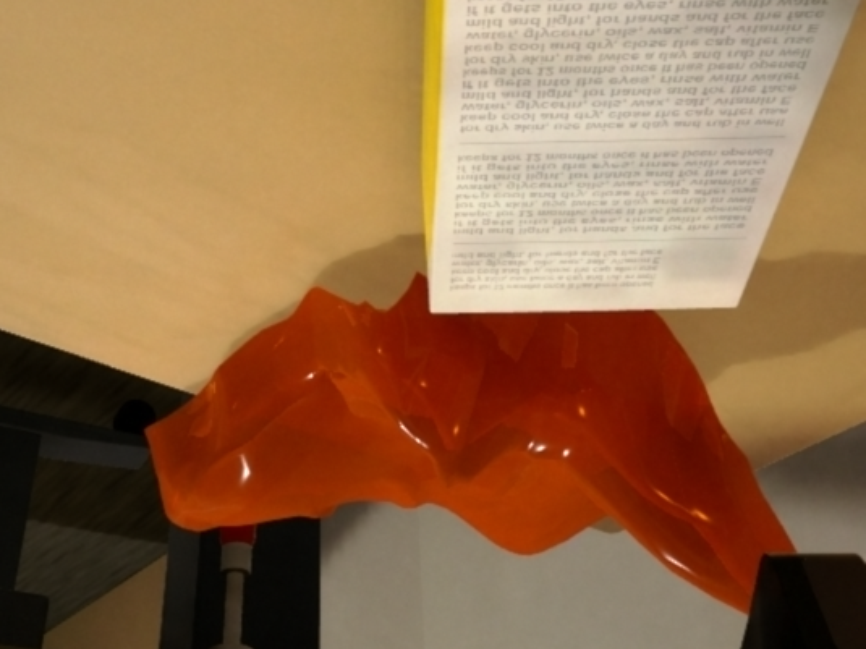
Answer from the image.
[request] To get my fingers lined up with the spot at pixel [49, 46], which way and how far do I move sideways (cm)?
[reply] Left: 5cm
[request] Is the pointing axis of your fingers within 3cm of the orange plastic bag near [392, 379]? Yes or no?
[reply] No
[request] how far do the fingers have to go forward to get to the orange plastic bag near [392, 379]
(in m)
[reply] 0.10m
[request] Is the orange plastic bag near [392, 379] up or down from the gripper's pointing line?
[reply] Down
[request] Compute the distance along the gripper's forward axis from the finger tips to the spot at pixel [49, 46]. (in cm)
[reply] 10cm
